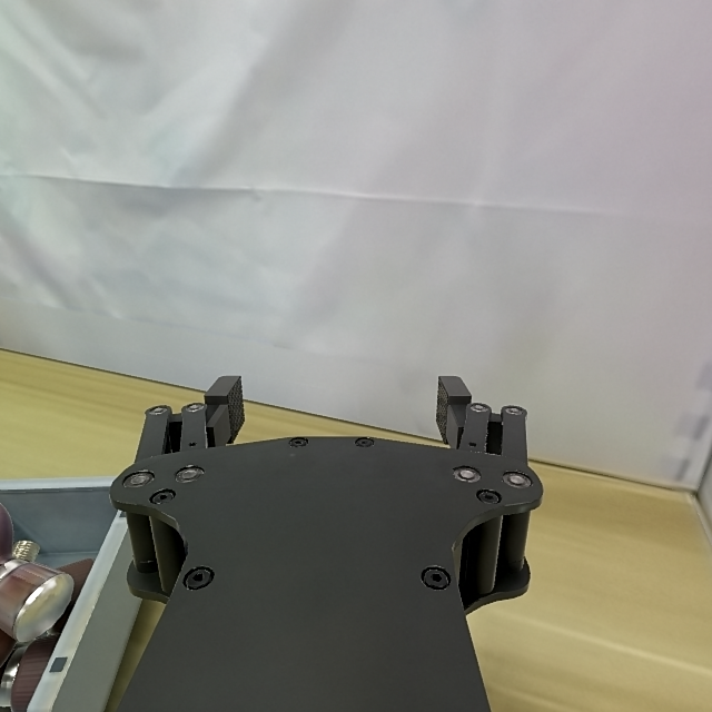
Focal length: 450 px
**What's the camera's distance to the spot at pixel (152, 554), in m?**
0.097

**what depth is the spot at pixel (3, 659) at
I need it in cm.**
23.5

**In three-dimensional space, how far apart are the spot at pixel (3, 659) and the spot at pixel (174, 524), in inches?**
9.9

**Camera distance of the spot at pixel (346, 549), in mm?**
75

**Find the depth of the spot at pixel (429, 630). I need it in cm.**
6.1

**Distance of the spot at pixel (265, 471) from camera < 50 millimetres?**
nope

